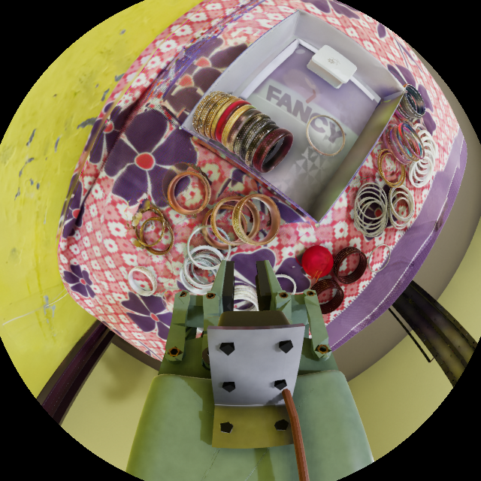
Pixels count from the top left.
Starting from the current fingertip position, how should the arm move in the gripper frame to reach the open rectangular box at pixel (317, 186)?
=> Roughly 112mm to the right, 72mm up and 114mm forward.
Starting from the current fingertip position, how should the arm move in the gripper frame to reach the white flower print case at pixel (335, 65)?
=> Roughly 139mm to the right, 278mm up and 97mm forward.
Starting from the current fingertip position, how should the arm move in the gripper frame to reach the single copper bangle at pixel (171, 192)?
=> Roughly 109mm to the left, 60mm up and 116mm forward.
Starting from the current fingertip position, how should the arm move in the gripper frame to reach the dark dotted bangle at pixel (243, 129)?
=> Roughly 1mm to the left, 138mm up and 61mm forward.
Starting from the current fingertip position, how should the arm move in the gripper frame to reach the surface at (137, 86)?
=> Roughly 185mm to the left, 266mm up and 142mm forward.
